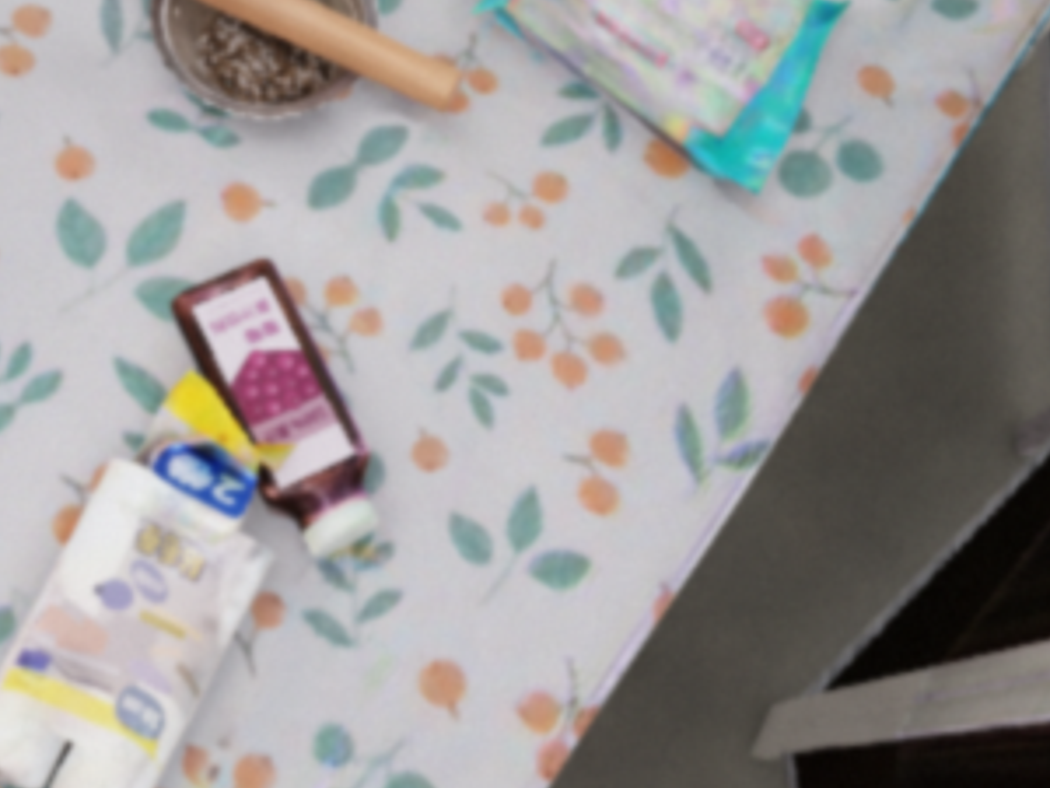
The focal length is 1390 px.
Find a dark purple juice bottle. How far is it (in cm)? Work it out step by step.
Pixel: (295, 408)
Edges: (216, 277), (333, 511)
Size in pixels = √((333 - 216)² + (511 - 277)²) = 262 px
Physical size ≈ 14.5 cm
Depth = focal length · physical size / size in pixels = 1390 · 14.5 / 262 = 76.9 cm
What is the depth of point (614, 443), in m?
0.810
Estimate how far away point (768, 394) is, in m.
0.834
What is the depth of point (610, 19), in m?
0.856
